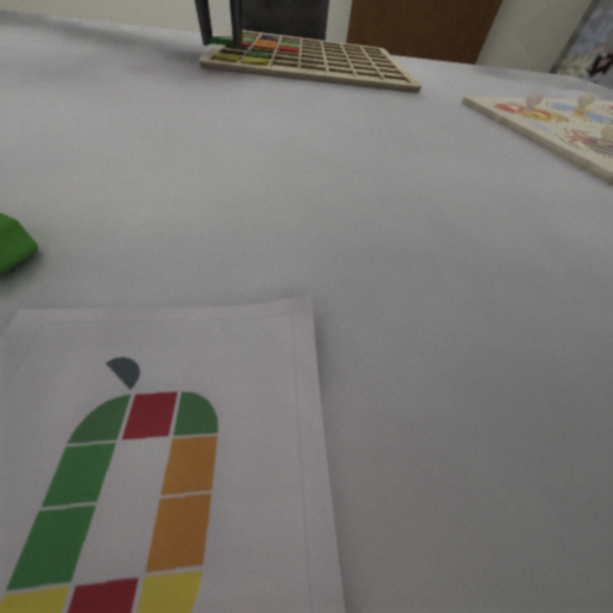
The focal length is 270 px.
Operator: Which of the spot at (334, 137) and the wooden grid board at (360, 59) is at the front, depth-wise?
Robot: The spot at (334, 137).
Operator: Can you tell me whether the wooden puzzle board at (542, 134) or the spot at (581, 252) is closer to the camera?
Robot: The spot at (581, 252).
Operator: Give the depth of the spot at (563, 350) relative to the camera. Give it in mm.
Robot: Approx. 87 mm.
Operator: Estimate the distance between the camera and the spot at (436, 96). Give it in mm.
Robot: Approx. 282 mm.
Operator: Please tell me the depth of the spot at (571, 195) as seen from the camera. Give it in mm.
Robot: Approx. 160 mm.
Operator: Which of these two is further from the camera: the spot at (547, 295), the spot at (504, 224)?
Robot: The spot at (504, 224).
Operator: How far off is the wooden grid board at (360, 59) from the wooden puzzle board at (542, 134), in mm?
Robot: Approx. 258 mm.
